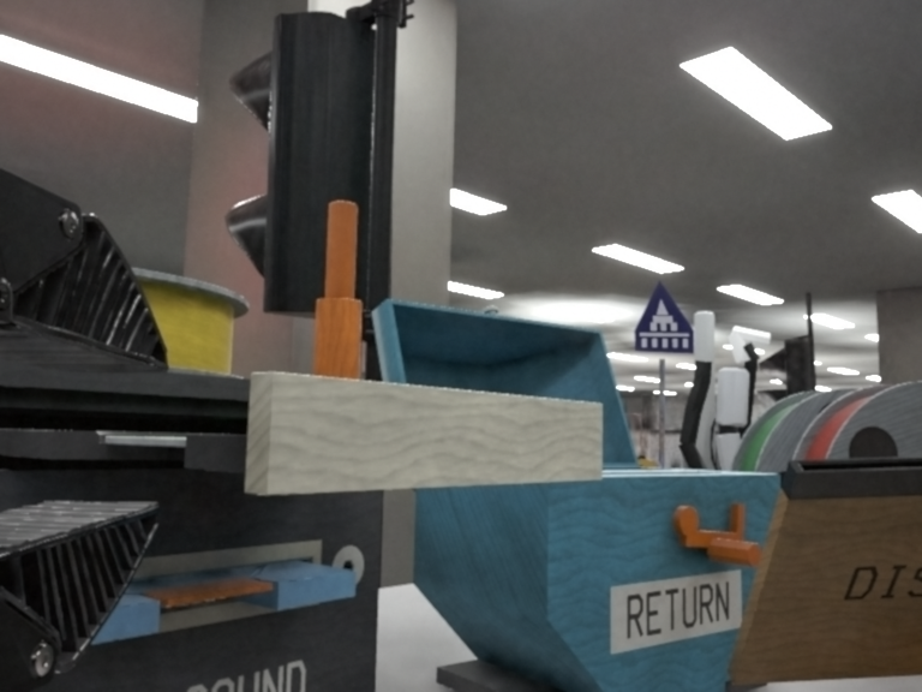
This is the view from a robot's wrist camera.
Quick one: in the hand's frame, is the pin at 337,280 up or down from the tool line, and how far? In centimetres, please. 7.7 up
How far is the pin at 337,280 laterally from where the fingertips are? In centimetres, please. 1.0 right
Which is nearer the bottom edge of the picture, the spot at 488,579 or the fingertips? the spot at 488,579
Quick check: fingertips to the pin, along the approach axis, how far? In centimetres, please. 20.8
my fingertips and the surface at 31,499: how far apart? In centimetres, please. 10.9
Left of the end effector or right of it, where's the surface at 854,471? right
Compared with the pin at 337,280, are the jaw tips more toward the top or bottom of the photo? bottom
